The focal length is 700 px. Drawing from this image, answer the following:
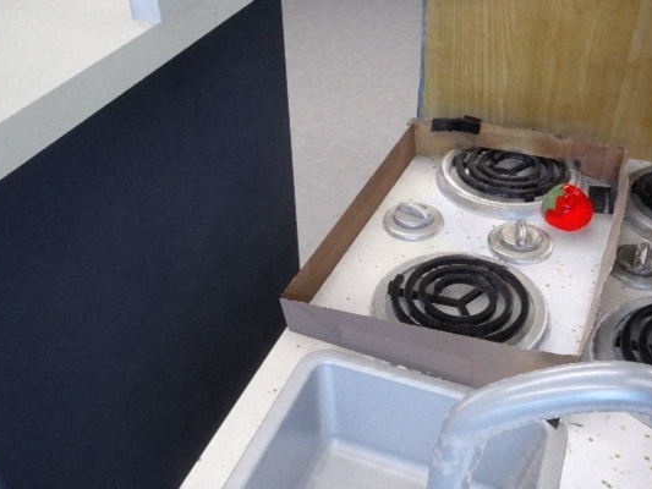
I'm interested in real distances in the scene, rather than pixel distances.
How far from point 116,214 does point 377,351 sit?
227 mm

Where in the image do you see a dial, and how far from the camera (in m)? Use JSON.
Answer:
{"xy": [404, 215], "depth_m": 0.624}

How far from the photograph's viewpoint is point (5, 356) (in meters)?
0.462

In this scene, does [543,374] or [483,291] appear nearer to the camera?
[543,374]

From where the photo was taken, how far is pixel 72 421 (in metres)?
0.546

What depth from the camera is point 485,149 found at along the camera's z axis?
27.75 inches

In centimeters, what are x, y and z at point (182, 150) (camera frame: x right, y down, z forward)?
(-12.6, -8.2, 61.0)

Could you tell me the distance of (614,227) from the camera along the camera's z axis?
571 mm

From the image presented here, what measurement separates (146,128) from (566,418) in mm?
376

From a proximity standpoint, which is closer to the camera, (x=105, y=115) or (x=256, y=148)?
(x=105, y=115)

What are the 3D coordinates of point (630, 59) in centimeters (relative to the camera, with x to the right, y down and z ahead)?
(28.1, -17.1, 64.8)

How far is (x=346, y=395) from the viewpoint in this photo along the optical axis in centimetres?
50.5

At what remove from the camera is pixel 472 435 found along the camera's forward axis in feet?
0.869

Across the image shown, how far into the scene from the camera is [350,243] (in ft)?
1.997

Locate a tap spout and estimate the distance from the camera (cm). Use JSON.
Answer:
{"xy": [526, 394], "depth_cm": 25.2}

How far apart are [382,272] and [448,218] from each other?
0.098 meters

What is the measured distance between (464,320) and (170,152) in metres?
0.282

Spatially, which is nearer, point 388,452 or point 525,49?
point 388,452

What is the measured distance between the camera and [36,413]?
50.4 centimetres
